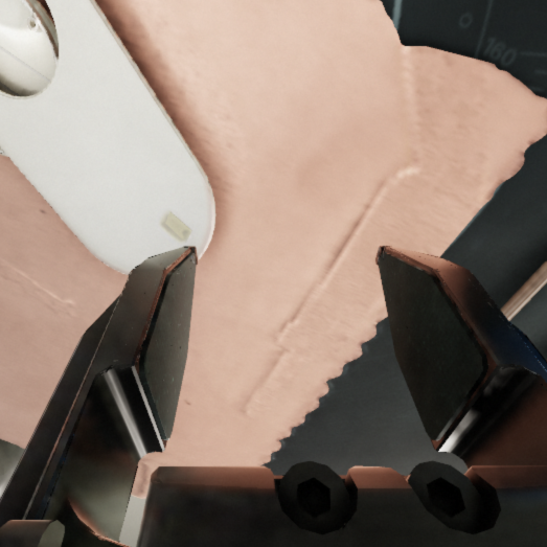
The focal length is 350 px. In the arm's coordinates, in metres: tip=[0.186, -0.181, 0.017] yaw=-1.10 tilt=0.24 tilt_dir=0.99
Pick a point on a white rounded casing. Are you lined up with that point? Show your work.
White rounded casing: pixel (136, 191)
Where the gripper would land: (290, 216)
Gap right in the picture ~ -0.055 m
Gap up in the picture ~ 0.010 m
Picture right, in the arm's axes = (cos(yaw), sin(yaw)) = (cos(-1.10), sin(-1.10)) = (0.454, -0.891)
Picture up, in the arm's axes = (-sin(yaw), cos(yaw)) = (0.891, 0.454)
Move = gap right * picture right + gap up * picture up = -0.055 * (0.454, -0.891) + 0.010 * (0.891, 0.454) = (-0.016, 0.054) m
Goal = tip + move = (0.186, -0.181) + (-0.016, 0.054) = (0.170, -0.127) m
Distance to move = sqrt((-0.016)**2 + 0.054**2) = 0.056 m
Lined up (within 0.02 m)? 0.056 >= 0.02, so no
